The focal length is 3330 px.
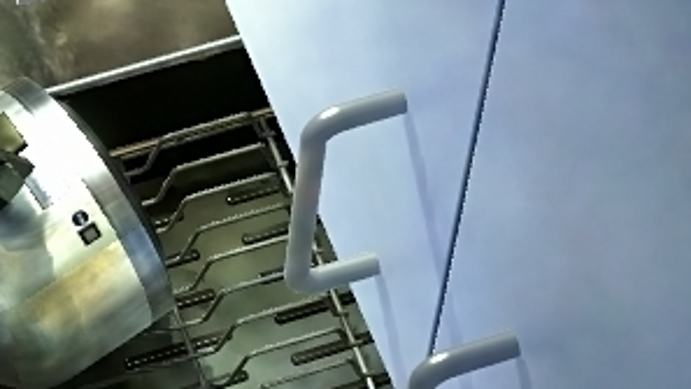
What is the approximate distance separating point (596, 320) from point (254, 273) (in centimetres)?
130.0

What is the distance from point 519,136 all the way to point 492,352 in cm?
7.8

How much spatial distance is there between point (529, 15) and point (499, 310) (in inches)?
4.91

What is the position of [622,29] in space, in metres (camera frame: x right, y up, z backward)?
(0.064, 0.038, -0.771)

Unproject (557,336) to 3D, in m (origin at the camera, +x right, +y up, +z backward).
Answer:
(0.056, -0.038, -0.885)

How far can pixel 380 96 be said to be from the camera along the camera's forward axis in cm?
95.8

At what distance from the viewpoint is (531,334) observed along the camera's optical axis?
90.7 centimetres

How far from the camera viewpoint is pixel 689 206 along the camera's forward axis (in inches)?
29.98

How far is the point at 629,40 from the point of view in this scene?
0.77 metres

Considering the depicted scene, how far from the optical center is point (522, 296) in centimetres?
90.5

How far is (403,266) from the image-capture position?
1014mm

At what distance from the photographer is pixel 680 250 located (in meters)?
0.78

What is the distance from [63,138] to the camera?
189.6 centimetres

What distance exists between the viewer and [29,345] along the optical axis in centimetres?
189.6

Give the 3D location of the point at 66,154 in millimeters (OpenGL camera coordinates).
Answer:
(-159, 23, -1892)
